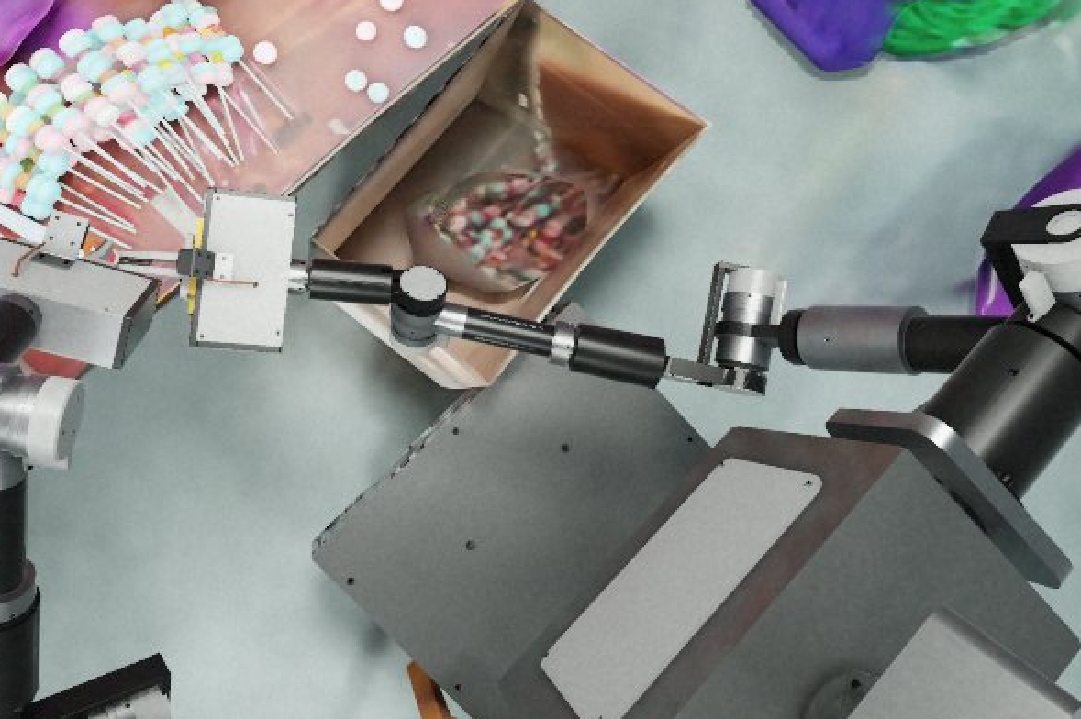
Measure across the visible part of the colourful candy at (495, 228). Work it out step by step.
Physical size ≈ 21.0 cm
Opposite edges: (495, 172), (495, 293)
Size in pixels = 293 - 172 = 121 px
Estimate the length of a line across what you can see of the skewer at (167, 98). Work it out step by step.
Physical size ≈ 17.7 cm
Opposite edges: (100, 18), (219, 159)
Size in pixels = √((219 - 100)² + (159 - 18)²) = 185 px
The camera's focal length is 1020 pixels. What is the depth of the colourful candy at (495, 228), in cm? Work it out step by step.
Depth = focal length · physical size / size in pixels = 1020 · 21.0 / 121 = 177.0 cm
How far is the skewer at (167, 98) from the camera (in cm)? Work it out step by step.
Depth = focal length · physical size / size in pixels = 1020 · 17.7 / 185 = 97.6 cm
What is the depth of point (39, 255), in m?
0.78
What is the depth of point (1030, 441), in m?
0.72
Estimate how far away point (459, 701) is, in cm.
138.4
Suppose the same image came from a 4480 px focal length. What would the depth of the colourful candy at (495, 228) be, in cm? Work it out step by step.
Depth = focal length · physical size / size in pixels = 4480 · 21.0 / 121 = 777.5 cm
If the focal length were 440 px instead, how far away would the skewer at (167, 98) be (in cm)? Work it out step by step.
Depth = focal length · physical size / size in pixels = 440 · 17.7 / 185 = 42.1 cm
